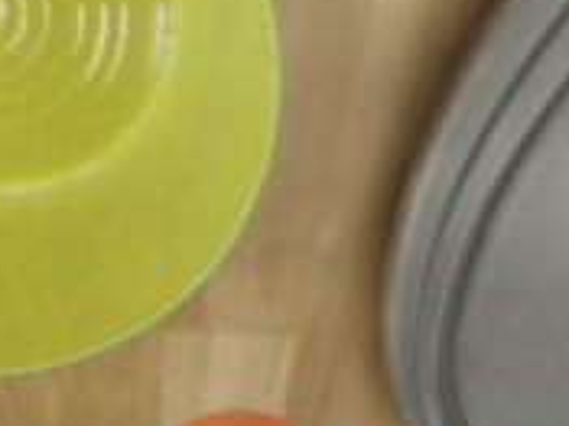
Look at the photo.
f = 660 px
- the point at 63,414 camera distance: 206 millimeters
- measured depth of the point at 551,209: 175 millimeters
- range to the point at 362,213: 172 millimeters
